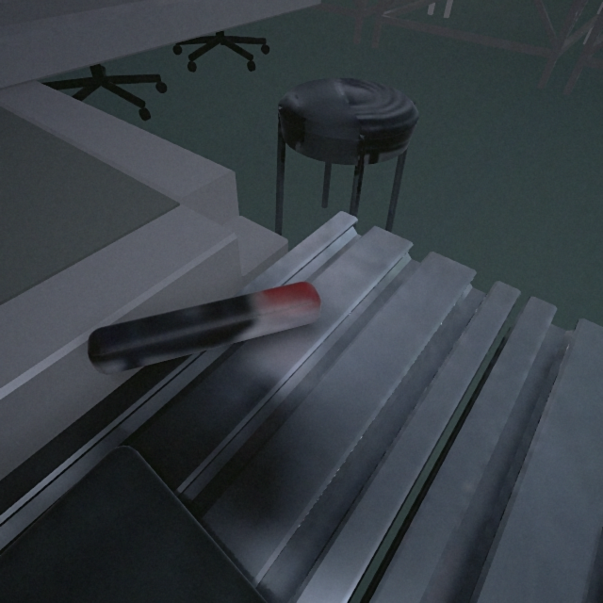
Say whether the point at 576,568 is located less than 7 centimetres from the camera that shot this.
No.
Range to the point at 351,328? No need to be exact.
16 centimetres.
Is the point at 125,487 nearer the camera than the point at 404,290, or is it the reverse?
The point at 125,487.
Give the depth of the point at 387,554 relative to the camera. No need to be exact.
12 centimetres.
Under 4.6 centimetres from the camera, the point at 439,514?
No.
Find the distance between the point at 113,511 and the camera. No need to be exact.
9 centimetres.
